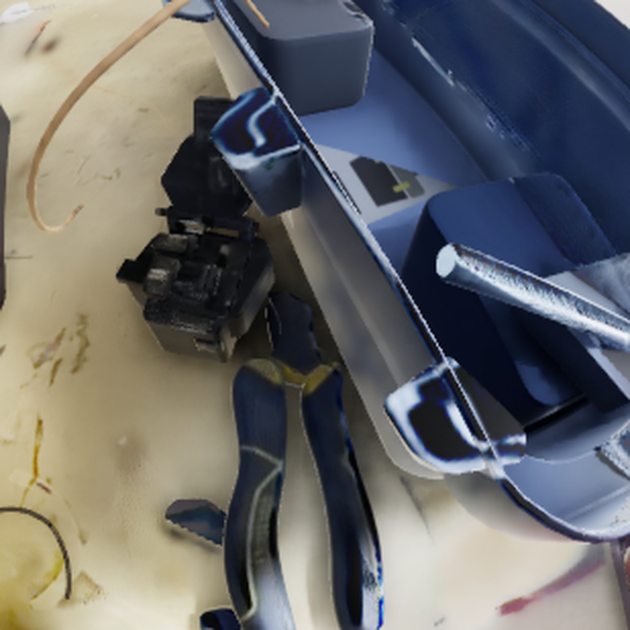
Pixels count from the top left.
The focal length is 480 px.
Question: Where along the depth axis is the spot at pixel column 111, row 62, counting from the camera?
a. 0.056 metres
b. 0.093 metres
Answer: b

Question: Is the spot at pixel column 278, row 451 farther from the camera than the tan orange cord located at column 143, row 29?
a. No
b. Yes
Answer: b

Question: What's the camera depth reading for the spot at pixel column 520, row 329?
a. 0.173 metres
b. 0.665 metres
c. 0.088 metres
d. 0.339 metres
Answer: a

